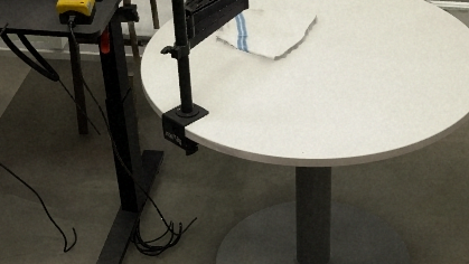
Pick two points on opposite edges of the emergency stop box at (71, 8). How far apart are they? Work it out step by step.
Actual span ≈ 10.1 cm
Edges: (56, 8), (96, 8)
Span in pixels = 96 - 56 = 40 px
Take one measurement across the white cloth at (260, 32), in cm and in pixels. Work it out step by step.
Actual span ≈ 23.3 cm
Edges: (217, 32), (304, 34)
Span in pixels = sqrt((304 - 217)^2 + (34 - 32)^2) = 87 px
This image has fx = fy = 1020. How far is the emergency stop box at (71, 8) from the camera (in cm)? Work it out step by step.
Distance from the camera = focal length * actual span / span in pixels = 1020 * 10.1 / 40 = 257.6 cm
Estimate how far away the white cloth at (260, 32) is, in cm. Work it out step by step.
Distance from the camera = focal length * actual span / span in pixels = 1020 * 23.3 / 87 = 273.2 cm
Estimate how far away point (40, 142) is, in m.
3.539
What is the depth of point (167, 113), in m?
2.415
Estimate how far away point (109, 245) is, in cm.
301.1
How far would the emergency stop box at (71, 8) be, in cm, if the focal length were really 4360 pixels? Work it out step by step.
Distance from the camera = focal length * actual span / span in pixels = 4360 * 10.1 / 40 = 1100.9 cm
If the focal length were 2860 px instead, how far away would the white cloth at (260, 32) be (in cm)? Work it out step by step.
Distance from the camera = focal length * actual span / span in pixels = 2860 * 23.3 / 87 = 766.0 cm
